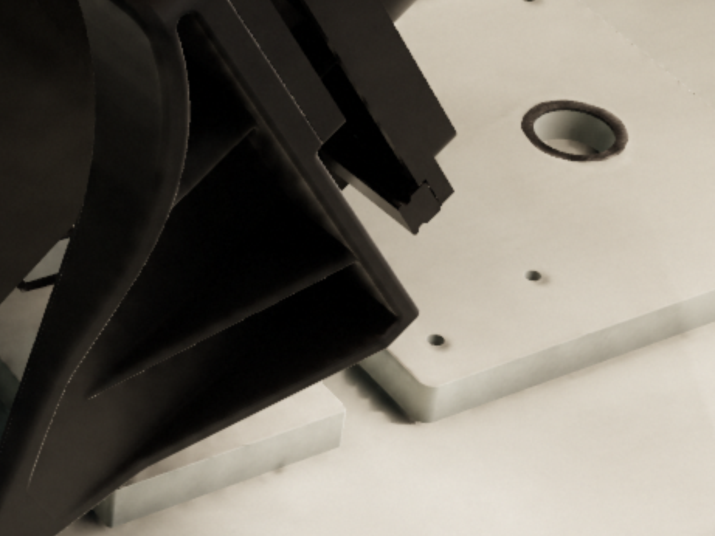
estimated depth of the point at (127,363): 474 mm.
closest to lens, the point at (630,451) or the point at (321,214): The point at (321,214).
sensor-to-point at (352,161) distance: 492 mm.
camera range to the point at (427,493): 529 mm.
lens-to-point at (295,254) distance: 473 mm.
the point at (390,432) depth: 541 mm.
